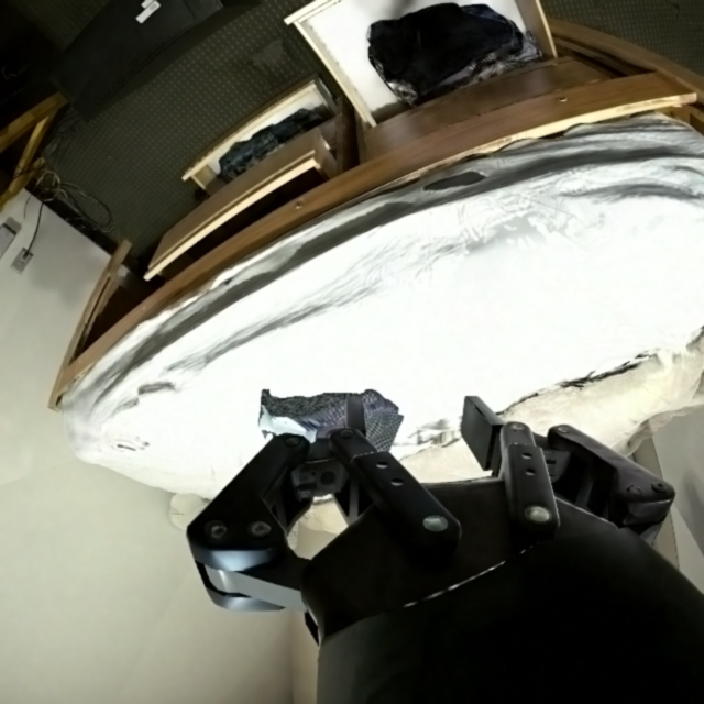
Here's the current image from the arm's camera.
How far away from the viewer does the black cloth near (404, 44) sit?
65.9 centimetres
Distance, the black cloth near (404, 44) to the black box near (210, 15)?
49.7 centimetres
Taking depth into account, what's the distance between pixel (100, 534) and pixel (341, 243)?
156.3 centimetres
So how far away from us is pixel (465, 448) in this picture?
65.2 centimetres
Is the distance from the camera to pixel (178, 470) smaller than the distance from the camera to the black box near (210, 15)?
no
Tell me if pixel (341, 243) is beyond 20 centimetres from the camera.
yes
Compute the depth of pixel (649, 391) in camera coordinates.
48.0 centimetres
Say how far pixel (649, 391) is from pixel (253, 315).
71.0 centimetres
